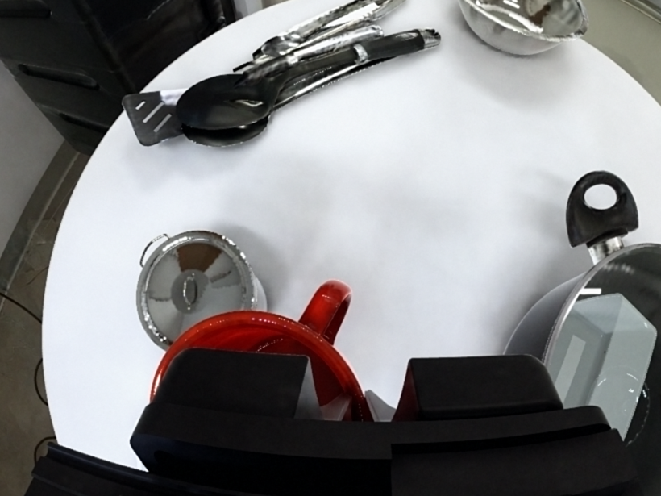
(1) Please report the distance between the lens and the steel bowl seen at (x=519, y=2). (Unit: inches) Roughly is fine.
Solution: Somewhere near 18 inches.
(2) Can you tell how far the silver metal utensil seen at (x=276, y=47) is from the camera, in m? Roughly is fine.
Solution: The camera is 0.43 meters from the silver metal utensil seen at (x=276, y=47).
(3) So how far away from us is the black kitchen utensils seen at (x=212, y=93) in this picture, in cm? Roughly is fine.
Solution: Approximately 40 centimeters.
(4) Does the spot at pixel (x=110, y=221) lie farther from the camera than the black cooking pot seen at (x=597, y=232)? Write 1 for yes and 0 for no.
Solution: 1
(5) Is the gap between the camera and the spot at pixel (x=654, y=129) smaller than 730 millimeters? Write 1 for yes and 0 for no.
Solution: 1
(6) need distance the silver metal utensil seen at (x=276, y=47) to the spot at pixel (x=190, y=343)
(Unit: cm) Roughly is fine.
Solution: That's roughly 39 centimeters.
